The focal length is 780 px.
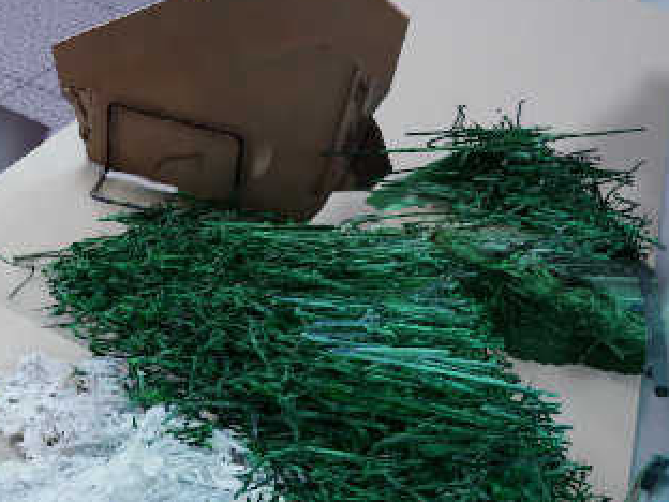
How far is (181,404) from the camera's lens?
0.499 metres

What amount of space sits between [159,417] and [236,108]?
0.987 ft

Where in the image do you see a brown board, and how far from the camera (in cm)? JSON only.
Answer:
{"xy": [258, 67], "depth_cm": 65.5}

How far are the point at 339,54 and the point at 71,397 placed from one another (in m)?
0.334

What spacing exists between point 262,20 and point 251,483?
36.7cm

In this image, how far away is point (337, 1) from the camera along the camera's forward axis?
0.600 meters

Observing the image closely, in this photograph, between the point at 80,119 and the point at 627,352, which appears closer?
the point at 627,352

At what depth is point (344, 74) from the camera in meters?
0.632

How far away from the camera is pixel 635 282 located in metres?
0.770

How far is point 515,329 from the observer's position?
71.0cm

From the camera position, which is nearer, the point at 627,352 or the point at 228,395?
the point at 228,395

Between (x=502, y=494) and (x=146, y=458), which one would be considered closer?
(x=146, y=458)

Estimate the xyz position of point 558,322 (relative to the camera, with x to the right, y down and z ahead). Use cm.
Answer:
(18.6, 6.0, 70.7)

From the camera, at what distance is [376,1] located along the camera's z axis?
591 millimetres

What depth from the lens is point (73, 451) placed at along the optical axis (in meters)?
0.483

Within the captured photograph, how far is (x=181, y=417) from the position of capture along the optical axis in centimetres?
52.2

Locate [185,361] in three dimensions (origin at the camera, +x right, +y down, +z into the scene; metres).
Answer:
(-0.102, 0.076, 0.524)

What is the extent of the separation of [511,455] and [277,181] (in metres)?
0.320
